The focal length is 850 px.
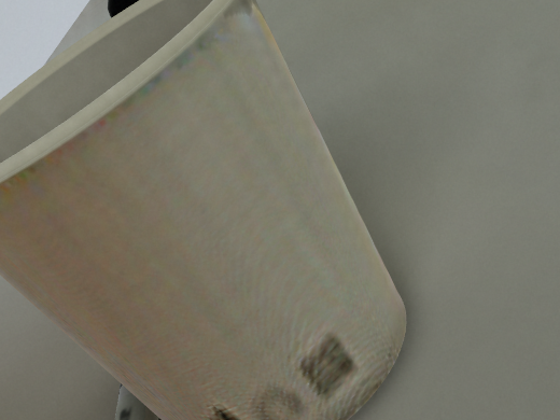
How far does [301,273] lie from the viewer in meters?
0.138

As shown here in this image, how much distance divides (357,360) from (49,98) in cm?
8.3

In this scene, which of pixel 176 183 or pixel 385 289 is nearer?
pixel 176 183

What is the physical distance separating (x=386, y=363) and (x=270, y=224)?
3.8 centimetres

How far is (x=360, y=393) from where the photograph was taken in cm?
15.0

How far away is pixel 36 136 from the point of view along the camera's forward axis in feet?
0.567

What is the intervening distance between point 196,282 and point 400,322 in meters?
0.047

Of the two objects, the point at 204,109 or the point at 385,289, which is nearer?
the point at 204,109

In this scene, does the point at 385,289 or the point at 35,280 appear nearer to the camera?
the point at 35,280

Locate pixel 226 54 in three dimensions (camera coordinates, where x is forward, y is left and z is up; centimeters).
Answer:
(12.5, 0.8, 2.3)

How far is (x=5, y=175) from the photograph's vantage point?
115 mm

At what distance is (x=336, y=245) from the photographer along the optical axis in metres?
0.144

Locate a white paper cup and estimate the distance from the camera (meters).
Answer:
(133, 219), 0.122 meters

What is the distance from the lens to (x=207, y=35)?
0.122m

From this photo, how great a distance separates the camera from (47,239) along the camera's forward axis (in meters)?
0.124

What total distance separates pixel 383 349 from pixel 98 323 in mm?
51

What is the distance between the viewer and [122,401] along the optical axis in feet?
0.584

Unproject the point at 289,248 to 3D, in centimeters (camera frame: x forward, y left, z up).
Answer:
(13.5, -0.1, -0.6)
